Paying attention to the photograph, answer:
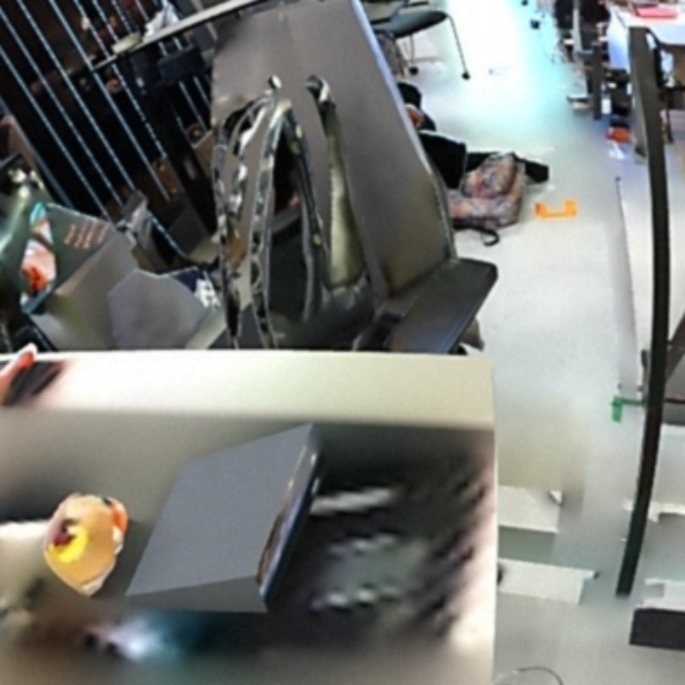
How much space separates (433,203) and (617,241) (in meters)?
1.216

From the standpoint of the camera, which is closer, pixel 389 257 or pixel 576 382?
pixel 389 257

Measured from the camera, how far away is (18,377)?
0.418 meters

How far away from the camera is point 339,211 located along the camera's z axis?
80.5 cm

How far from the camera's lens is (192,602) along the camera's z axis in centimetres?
22.7

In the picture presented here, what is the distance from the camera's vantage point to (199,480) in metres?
0.267

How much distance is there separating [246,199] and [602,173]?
1.571 metres

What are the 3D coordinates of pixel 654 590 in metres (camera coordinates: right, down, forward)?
(0.623, 0.448, 0.877)

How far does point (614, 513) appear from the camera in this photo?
3.350 ft

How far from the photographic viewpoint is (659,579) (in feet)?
2.912

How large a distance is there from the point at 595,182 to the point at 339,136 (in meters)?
1.527

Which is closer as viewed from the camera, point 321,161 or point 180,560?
point 180,560

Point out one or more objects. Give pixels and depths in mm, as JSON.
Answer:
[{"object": "rucksack", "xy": [487, 196], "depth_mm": 1809}]

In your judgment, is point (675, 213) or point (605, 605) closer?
point (605, 605)

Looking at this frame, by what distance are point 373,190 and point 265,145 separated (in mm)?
212

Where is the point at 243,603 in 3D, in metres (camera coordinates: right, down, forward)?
(-0.043, 0.115, 0.221)

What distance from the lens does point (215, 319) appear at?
1.940 metres

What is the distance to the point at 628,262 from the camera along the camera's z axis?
1551 mm
